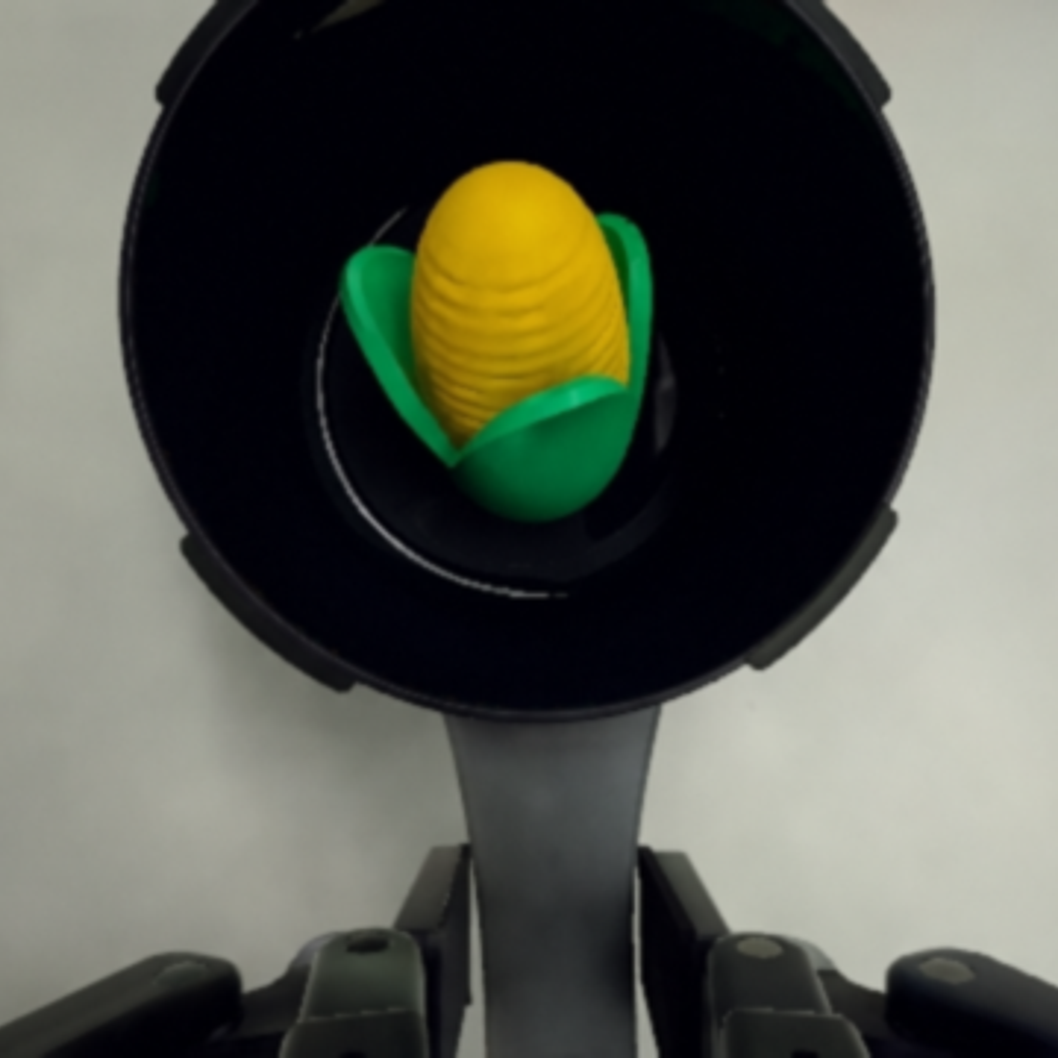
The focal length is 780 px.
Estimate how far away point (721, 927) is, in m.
0.099
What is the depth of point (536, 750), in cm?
11.6
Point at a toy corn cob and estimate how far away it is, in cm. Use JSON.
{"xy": [509, 242], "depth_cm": 11.1}
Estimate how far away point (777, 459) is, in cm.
15.4
